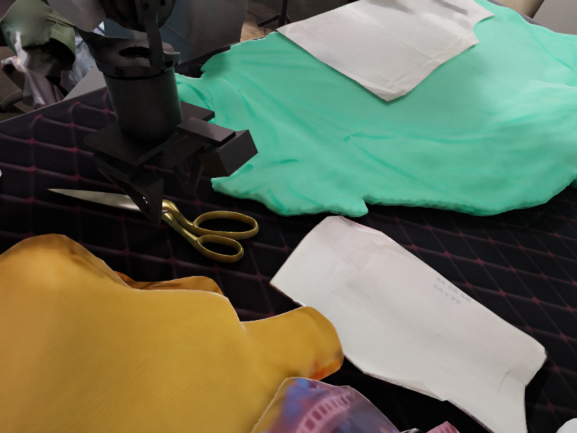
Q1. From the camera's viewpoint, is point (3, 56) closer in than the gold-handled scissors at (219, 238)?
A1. No.

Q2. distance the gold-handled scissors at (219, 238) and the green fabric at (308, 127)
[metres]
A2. Roughly 0.268 m.

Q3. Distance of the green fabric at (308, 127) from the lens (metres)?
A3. Roughly 0.619 m.

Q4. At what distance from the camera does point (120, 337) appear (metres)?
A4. Roughly 0.226 m.

